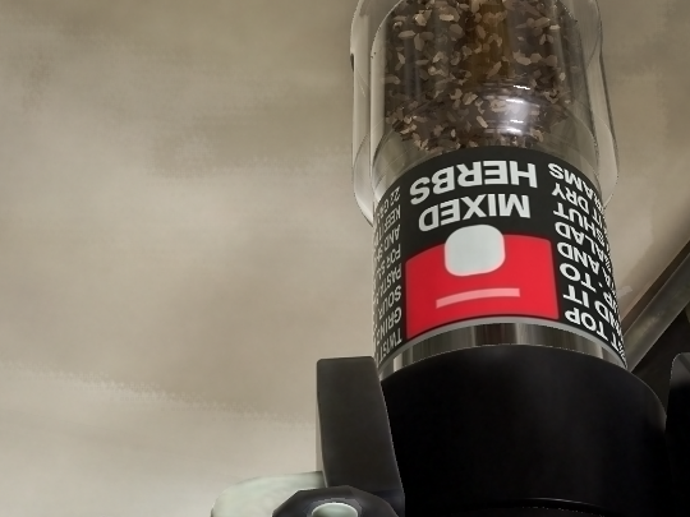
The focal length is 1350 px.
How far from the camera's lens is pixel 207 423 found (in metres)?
0.327

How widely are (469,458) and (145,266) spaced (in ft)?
0.472

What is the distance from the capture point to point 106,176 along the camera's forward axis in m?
0.269

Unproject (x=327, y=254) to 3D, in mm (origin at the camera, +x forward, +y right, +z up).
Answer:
(288, -4, 1)

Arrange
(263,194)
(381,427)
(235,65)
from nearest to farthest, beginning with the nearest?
1. (381,427)
2. (235,65)
3. (263,194)

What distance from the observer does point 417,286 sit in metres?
0.183

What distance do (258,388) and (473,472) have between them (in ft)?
0.547

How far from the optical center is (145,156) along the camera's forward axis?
0.266 metres

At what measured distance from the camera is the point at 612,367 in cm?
16.8

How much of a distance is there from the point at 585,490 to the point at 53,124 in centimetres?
14.4

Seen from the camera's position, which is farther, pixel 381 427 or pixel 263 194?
pixel 263 194

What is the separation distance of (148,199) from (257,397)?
68mm

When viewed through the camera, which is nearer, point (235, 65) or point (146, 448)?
point (235, 65)

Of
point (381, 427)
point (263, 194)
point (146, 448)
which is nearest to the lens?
point (381, 427)

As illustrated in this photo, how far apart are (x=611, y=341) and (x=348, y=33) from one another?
92 mm

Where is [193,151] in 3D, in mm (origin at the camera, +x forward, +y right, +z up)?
(266, -30, 21)

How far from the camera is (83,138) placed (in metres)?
0.262

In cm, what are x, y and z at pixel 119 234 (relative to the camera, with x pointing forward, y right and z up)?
(28.0, -4.7, 0.5)

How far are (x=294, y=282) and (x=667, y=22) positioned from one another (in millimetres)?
95

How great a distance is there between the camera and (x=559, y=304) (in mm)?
177

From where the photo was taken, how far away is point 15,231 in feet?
0.912

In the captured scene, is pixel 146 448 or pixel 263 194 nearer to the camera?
pixel 263 194

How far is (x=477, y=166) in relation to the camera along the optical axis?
192mm
